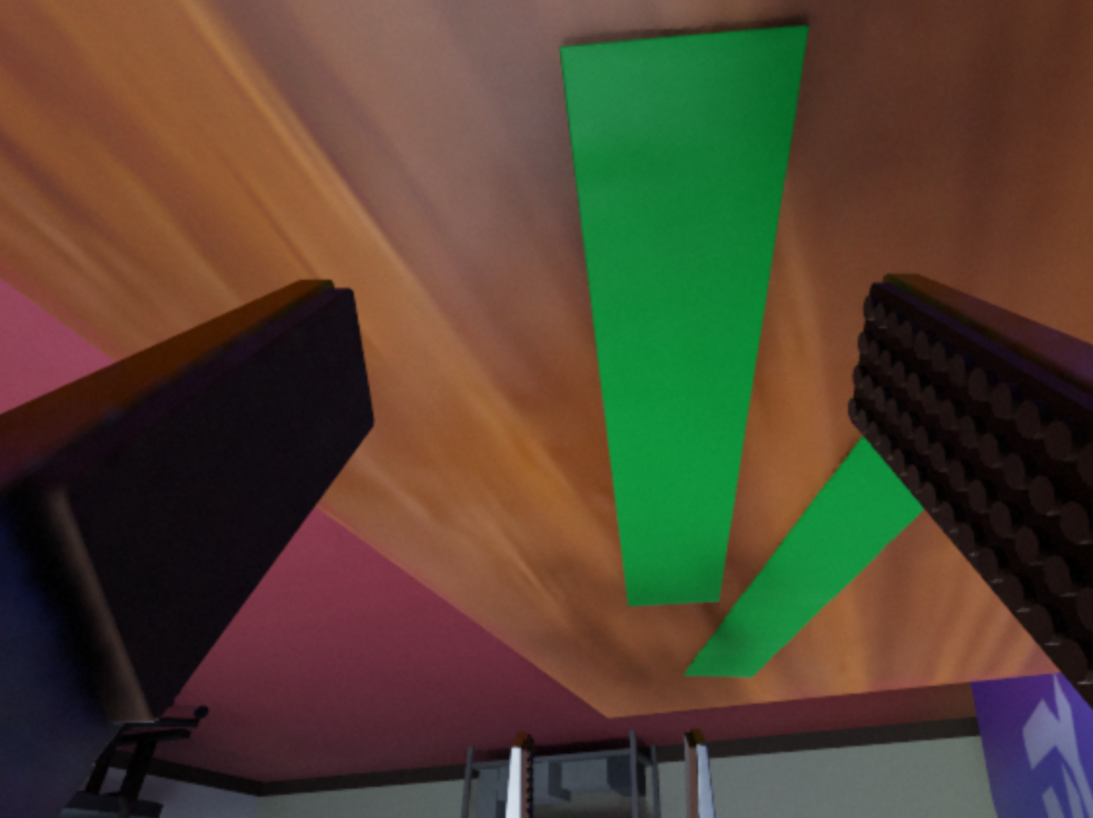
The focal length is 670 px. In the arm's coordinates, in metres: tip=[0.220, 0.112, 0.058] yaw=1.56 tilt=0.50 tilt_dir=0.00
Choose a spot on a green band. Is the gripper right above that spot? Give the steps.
Green band: pixel (677, 348)
Where the gripper would land: (602, 99)
Error right in the picture ≈ 0.023 m
Error up in the picture ≈ -0.078 m
Picture right, in the arm's axes = (cos(yaw), sin(yaw)) = (cos(1.56), sin(1.56)) = (0.011, 1.000)
Picture up, in the arm's axes = (-sin(yaw), cos(yaw)) = (-1.000, 0.011)
Move = error right · picture right + error up · picture up = 0.023 · (0.011, 1.000) + (-0.078) · (-1.000, 0.011) = (0.078, 0.022) m
New position = tip + move = (0.220, 0.112) + (0.078, 0.022) = (0.298, 0.134) m
Length of the move = √(0.078² + 0.022²) = 0.081 m
Lined up (within 0.02 m)? 0.081 ≥ 0.02, so no
